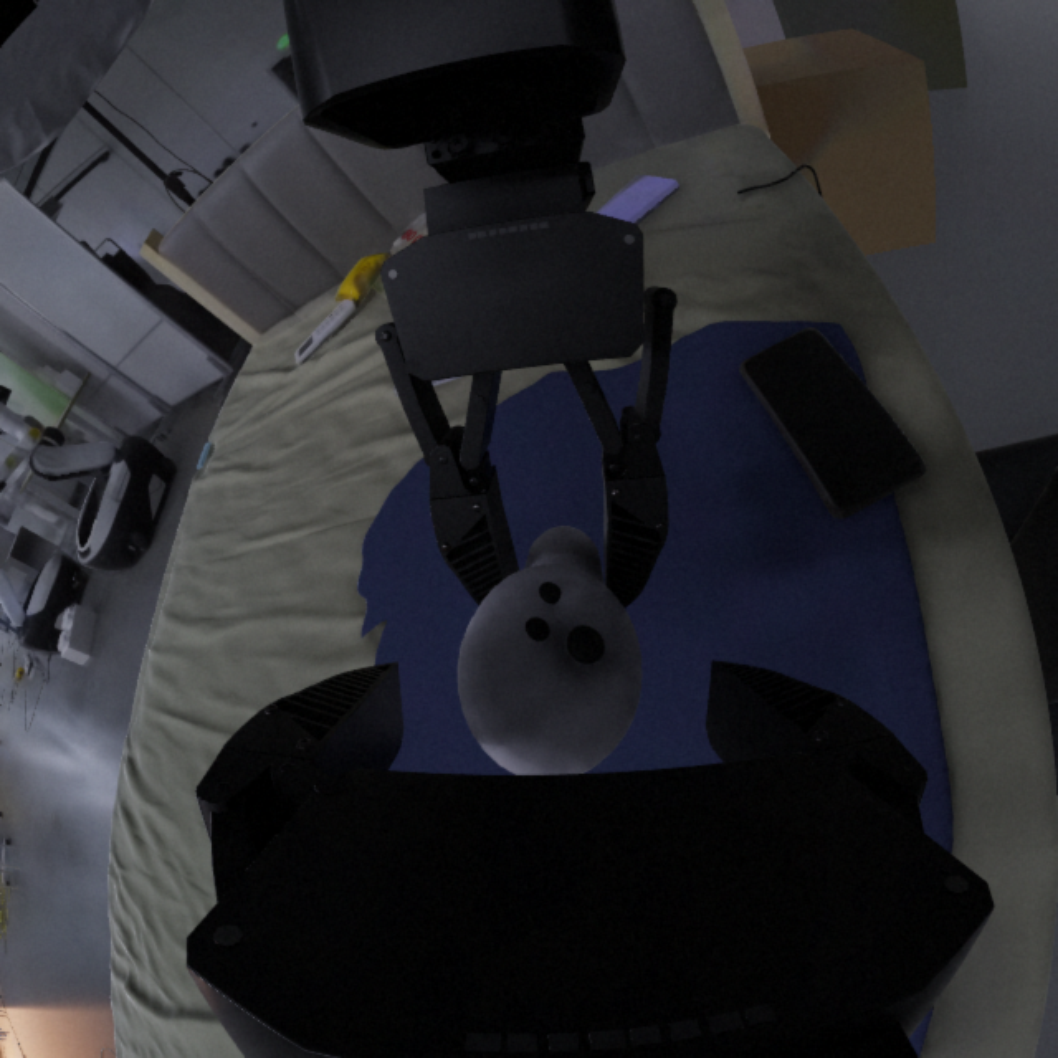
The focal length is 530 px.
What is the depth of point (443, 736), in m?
0.391
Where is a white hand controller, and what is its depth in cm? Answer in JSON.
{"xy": [528, 643], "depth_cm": 16.0}
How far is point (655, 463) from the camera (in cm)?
18.2
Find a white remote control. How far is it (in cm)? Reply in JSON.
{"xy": [316, 343], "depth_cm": 86.3}
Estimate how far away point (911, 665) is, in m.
0.251
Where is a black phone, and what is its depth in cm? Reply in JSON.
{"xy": [815, 427], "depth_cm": 34.1}
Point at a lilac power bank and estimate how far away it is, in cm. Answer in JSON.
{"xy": [648, 194], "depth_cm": 59.0}
